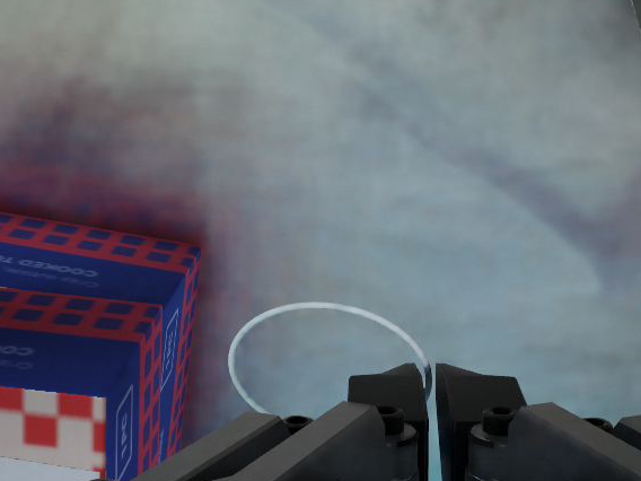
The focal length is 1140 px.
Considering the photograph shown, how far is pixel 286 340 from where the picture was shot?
14.54 inches

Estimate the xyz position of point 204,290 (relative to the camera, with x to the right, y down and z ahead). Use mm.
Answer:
(-37, 16, 366)

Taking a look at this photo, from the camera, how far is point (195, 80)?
34.2 cm

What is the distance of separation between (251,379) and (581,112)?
137 mm

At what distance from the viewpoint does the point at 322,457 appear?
0.457 feet

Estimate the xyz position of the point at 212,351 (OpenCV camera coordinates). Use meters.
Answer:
(-0.035, 0.036, 0.374)

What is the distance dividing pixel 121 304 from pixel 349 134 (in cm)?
8.7

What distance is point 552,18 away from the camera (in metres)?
0.324

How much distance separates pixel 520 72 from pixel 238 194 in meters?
0.094

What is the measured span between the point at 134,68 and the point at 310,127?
5.6cm

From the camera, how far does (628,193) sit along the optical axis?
0.340 m

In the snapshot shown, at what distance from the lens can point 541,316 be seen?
357mm

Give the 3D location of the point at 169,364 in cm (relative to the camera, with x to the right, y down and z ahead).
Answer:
(-4.4, 3.6, 33.6)

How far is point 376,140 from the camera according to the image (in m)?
0.343

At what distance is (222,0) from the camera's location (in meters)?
0.333

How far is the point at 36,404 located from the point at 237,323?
113 mm

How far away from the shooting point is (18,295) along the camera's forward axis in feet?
1.012
